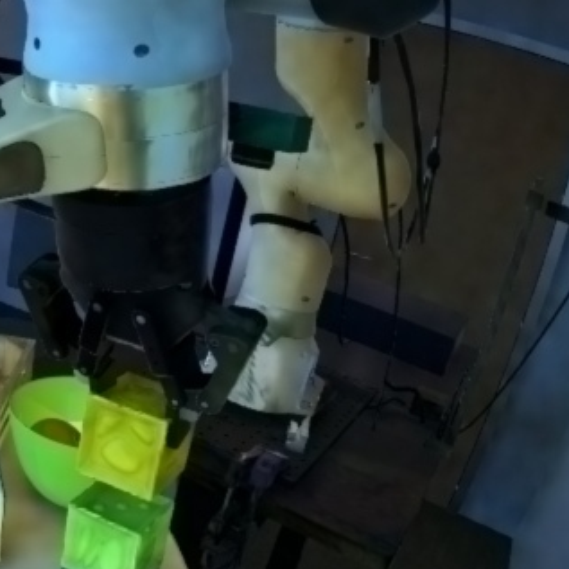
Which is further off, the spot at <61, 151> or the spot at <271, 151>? The spot at <271, 151>
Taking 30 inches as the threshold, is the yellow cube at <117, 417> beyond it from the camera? No
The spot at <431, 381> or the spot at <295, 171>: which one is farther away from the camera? The spot at <431, 381>
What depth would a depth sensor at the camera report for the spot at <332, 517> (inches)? 29.8 inches
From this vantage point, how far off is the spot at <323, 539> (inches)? 28.9 inches
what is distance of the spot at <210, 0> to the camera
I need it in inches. 9.7 inches
